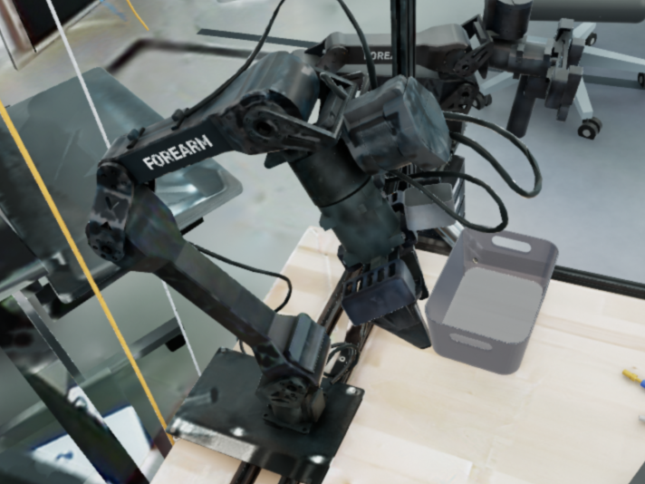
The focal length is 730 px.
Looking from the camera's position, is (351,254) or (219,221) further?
(219,221)

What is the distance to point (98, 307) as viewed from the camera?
2.269 m

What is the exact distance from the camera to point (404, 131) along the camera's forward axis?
548mm

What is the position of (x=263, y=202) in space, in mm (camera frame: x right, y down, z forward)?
(-208, -138, 2537)

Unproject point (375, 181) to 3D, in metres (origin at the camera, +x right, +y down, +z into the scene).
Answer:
(0.045, -0.051, 0.619)

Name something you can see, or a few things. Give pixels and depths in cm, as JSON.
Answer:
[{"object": "grey container", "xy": [464, 302], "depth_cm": 106.9}]

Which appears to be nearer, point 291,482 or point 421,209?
point 421,209

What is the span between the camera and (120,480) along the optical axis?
157.6 cm

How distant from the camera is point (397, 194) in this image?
2.367ft

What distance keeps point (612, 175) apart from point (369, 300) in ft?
6.891

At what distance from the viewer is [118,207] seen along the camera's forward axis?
68.7 cm

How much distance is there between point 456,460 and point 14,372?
163.5 centimetres

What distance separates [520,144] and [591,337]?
0.478 m

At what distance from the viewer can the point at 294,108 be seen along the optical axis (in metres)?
0.558

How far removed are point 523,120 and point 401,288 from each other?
0.758 meters

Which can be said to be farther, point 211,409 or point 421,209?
point 211,409

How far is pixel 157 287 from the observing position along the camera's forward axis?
7.556ft

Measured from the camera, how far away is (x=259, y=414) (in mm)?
946
